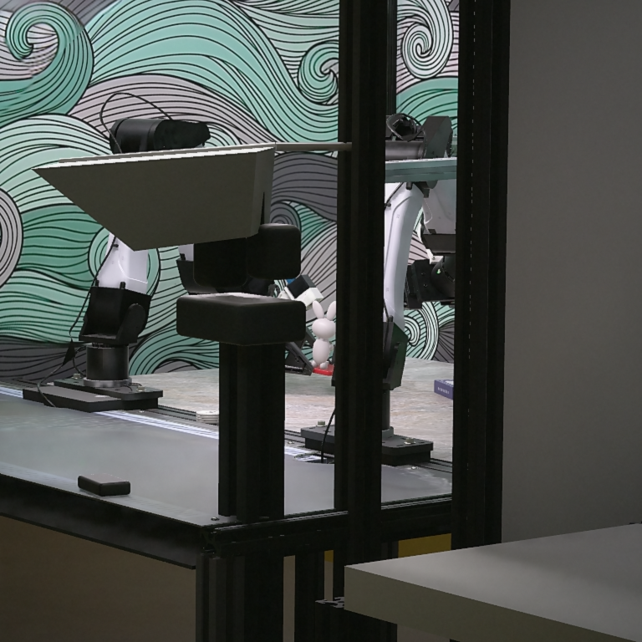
Please tell me the depth of the spot at (x=440, y=121) as seen from the camera. (in m) Roughly 3.48 meters.
Would you say the black rectangular block at pixel (x=89, y=484) sits under 1.9 meters away from the camera? No.
Distance of the spot at (x=298, y=567) from the lens? (in m) Roughly 4.76 meters.
I'm trying to tell which is farther from the camera, the spot at (x=461, y=150) or the spot at (x=83, y=33). The spot at (x=83, y=33).
